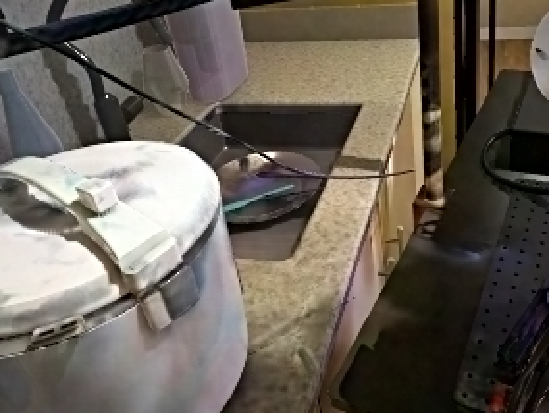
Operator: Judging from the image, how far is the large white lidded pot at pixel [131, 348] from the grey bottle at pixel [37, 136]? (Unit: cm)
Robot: around 56.0 centimeters
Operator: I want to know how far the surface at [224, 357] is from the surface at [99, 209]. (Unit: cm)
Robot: around 20.6 centimeters
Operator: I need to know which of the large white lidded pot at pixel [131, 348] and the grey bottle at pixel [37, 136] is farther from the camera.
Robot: the grey bottle
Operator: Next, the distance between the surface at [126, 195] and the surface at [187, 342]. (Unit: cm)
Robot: around 14.1 centimeters
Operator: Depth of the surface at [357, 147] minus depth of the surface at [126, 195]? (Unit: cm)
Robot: around 48.0 centimeters
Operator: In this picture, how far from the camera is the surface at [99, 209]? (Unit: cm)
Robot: around 44.9 centimeters
